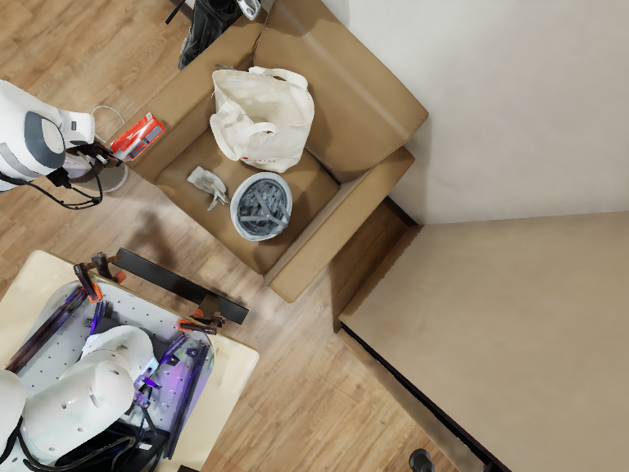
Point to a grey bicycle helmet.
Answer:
[257,224]

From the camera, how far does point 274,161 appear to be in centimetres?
124.1

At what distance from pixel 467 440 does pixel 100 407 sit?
787 millimetres

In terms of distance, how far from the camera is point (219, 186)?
1.225m

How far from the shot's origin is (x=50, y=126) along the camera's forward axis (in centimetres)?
64.8

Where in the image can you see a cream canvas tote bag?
[277, 102]

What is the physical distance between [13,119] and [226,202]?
663mm

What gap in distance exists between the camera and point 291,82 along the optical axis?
99.8 centimetres

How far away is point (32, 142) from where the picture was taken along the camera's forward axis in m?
0.608

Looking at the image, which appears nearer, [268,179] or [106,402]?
[106,402]

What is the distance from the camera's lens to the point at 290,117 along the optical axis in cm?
117.6

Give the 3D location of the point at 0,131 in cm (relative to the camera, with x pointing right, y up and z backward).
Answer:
(-56.5, 18.8, -59.3)

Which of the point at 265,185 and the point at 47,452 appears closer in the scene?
the point at 47,452

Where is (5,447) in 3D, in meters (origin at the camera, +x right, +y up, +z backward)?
(-0.433, -0.297, -0.461)

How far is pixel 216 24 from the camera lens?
1.078m

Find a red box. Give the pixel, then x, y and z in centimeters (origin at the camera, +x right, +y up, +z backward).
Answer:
(147, 135), at (-47.5, 28.6, -93.8)

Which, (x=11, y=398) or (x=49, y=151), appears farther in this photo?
(x=49, y=151)

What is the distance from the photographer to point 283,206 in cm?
118.6

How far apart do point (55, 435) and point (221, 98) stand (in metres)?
0.939

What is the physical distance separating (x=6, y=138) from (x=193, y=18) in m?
0.824
